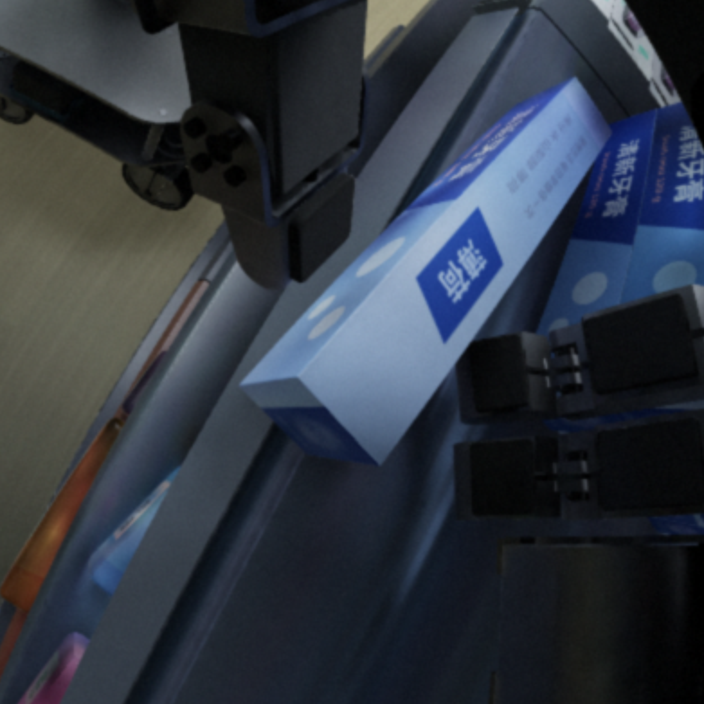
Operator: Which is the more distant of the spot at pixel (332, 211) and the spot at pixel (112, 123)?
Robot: spot at pixel (112, 123)
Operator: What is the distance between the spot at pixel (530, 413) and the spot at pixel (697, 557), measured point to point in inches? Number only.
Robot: 4.6
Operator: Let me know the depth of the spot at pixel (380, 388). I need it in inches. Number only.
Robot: 4.8
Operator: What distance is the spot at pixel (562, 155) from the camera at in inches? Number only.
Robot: 7.0
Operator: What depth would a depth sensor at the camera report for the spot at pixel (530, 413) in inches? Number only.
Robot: 5.7
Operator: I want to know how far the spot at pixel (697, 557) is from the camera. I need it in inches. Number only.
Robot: 1.2
